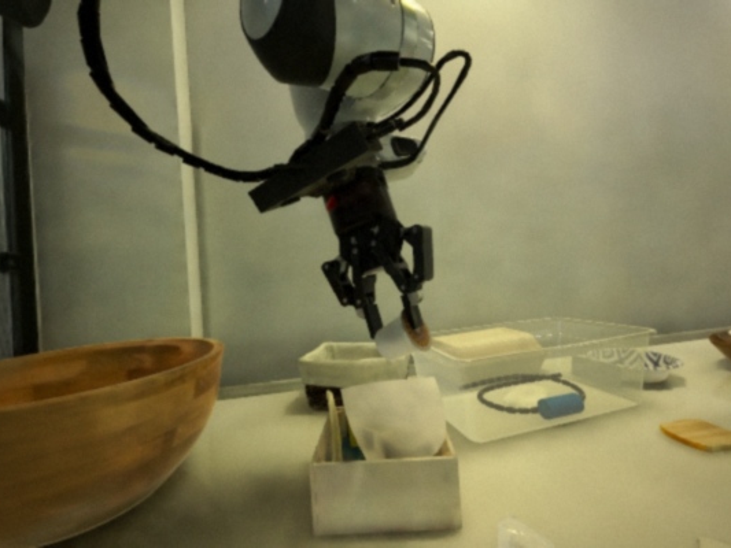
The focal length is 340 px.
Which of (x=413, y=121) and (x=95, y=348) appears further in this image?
(x=95, y=348)

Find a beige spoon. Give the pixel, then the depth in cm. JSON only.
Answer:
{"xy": [338, 455], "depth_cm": 36.1}

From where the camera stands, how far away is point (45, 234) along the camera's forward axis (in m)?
0.631

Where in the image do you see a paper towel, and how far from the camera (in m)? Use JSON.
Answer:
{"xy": [390, 417], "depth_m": 0.389}

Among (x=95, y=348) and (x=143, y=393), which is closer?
(x=143, y=393)

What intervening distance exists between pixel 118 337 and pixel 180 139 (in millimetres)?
393

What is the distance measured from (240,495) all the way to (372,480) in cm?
16.6

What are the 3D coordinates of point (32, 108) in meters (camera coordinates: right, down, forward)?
(-0.589, -0.293, 0.629)

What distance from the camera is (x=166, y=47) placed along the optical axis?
667 millimetres

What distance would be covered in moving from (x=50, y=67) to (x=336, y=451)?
0.818 metres

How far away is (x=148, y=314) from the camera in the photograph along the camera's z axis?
65.9 centimetres

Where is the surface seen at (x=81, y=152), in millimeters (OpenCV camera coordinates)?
(-514, -221, 642)

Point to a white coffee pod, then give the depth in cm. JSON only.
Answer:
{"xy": [392, 340], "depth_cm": 35.6}

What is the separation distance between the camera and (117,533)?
1.081ft

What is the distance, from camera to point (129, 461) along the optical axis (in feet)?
1.032

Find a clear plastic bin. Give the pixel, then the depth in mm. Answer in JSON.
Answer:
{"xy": [505, 358], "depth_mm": 426}

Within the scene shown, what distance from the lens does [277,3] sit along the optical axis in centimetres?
24.4

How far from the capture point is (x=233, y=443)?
1.617ft

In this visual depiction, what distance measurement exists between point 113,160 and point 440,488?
752mm

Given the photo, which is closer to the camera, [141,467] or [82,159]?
[141,467]

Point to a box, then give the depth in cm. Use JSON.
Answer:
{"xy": [366, 504], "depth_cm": 30.2}

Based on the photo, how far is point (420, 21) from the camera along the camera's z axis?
1.018 feet
